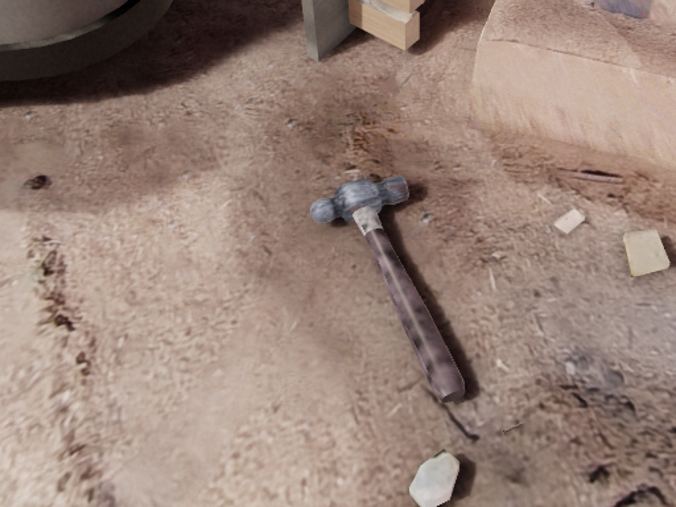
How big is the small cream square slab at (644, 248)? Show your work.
Real size ≈ 3.9 cm
Edges: (640, 231), (650, 271)
Apparent size = sqrt((650 - 640)^2 + (271 - 231)^2) = 41 px
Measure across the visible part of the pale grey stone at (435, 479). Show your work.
Real size ≈ 3.1 cm
Edges: (418, 471), (452, 488)
Apparent size = sqrt((452 - 418)^2 + (488 - 471)^2) = 38 px
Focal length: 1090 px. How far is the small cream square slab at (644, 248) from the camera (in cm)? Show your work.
Depth = focal length * real size / apparent size = 1090 * 3.9 / 41 = 103.7 cm
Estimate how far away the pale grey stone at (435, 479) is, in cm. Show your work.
Depth = focal length * real size / apparent size = 1090 * 3.1 / 38 = 88.9 cm
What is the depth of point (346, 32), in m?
1.189
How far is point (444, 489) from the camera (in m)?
0.859
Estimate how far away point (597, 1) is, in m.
1.011
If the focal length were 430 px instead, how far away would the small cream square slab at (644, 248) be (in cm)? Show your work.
Depth = focal length * real size / apparent size = 430 * 3.9 / 41 = 40.9 cm
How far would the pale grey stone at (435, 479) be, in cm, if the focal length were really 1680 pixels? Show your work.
Depth = focal length * real size / apparent size = 1680 * 3.1 / 38 = 137.1 cm
